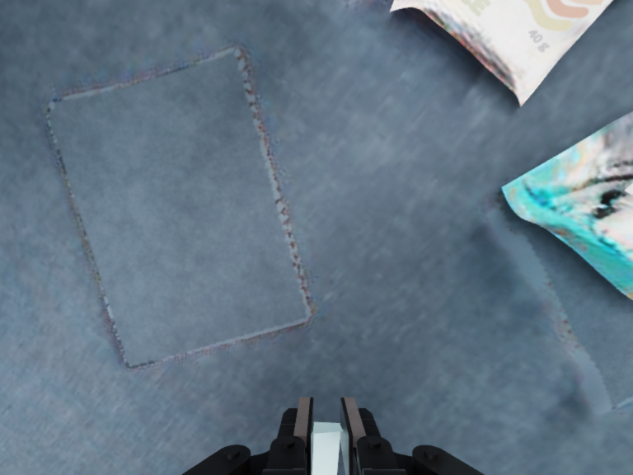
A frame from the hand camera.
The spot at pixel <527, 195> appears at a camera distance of 22.4 cm.
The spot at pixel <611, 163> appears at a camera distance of 20.6 cm.
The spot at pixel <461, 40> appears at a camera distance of 21.8 cm.
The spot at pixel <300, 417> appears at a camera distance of 13.2 cm.
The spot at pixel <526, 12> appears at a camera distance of 20.3 cm.
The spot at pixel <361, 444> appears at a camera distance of 11.1 cm.
